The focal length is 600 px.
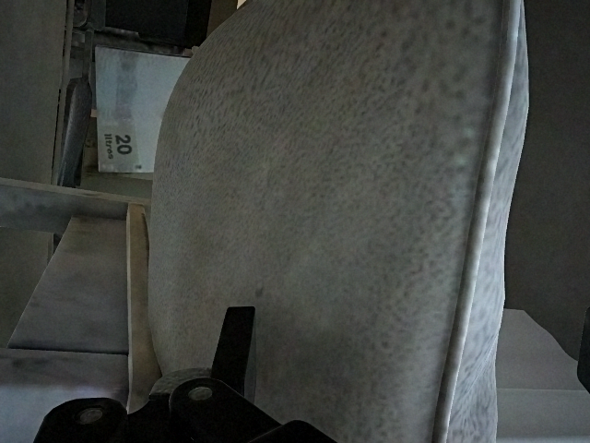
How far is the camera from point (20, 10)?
0.518m

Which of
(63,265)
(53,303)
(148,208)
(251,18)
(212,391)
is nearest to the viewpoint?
(212,391)

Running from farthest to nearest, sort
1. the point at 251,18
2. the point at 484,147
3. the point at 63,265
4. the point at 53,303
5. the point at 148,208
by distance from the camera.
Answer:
the point at 148,208 → the point at 63,265 → the point at 53,303 → the point at 251,18 → the point at 484,147

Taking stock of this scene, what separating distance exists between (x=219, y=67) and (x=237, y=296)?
107 mm

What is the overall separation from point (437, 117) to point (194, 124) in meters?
0.135

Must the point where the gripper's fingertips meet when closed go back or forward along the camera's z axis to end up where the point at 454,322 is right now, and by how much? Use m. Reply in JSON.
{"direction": "back", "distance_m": 0.031}

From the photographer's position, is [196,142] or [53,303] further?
[53,303]

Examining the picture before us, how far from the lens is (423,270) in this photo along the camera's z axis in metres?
0.139

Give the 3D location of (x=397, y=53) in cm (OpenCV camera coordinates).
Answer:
(2.4, -4.0, 14.3)

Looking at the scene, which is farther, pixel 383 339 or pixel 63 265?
pixel 63 265

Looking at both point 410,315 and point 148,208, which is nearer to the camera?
point 410,315

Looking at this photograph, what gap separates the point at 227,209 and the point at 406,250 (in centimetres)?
7.1

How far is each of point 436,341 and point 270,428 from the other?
56mm

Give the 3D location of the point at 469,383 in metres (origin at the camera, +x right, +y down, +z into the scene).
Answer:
(0.044, 0.041, 0.151)

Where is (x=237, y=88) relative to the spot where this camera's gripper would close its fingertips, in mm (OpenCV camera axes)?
(-52, -75, 46)

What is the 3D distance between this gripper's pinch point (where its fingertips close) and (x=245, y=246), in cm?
5.1

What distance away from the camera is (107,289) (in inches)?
11.59

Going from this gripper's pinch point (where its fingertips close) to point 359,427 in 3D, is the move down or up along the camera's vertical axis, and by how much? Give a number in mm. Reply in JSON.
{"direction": "down", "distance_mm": 23}

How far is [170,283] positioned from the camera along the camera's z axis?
0.219m

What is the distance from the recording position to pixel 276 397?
0.159 metres

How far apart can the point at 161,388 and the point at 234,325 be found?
26 millimetres

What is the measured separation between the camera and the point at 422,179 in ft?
0.457

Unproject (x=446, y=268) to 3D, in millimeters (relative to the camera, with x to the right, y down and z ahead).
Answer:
(35, 11, 138)

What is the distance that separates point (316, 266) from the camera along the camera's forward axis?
0.156 metres

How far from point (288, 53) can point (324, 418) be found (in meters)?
0.107

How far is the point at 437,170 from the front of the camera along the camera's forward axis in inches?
5.41

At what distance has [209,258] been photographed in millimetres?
194
